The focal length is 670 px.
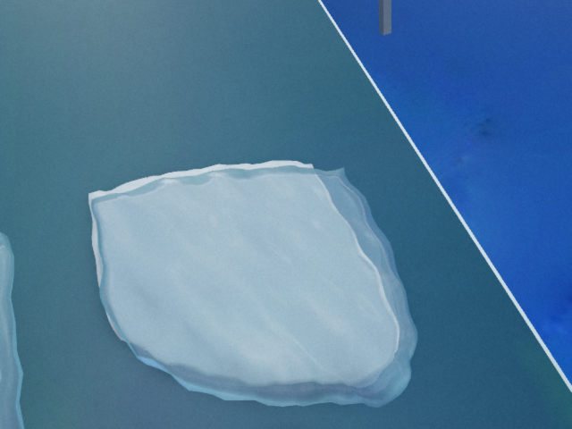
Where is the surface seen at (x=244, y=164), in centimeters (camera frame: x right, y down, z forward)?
(-2.8, -3.3, 44.6)

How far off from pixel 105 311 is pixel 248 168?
5.33 inches

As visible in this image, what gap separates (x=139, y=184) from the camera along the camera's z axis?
0.436m

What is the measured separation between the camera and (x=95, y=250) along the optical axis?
0.397 metres

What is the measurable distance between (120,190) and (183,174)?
0.138ft

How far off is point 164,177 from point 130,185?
2.2 centimetres

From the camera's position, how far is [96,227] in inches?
16.17

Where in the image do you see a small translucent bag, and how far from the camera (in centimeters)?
[255,305], 33.5 centimeters

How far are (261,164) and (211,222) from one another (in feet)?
0.223

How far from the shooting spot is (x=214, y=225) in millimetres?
393

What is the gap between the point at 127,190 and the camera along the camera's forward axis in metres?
0.432

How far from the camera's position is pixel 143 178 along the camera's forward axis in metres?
0.440

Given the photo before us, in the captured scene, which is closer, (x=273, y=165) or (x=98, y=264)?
(x=98, y=264)

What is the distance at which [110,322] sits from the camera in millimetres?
361

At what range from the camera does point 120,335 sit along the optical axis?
355mm

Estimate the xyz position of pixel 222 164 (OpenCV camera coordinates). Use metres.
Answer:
(-0.043, -0.033, 0.447)
